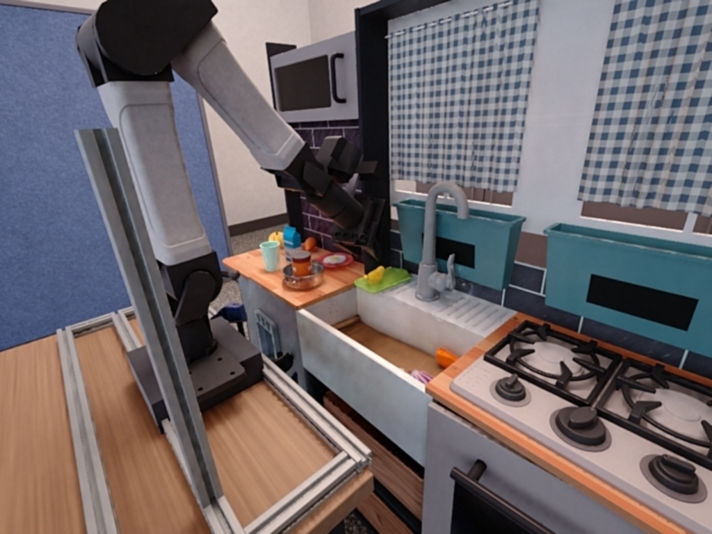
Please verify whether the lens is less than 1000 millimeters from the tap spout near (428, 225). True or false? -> True
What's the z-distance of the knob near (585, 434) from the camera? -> Roughly 371 millimeters
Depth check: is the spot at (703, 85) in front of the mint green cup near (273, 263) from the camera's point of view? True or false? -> True
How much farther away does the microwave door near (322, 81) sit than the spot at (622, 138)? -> Roughly 297 millimeters
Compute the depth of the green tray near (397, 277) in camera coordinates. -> Roughly 791 millimeters
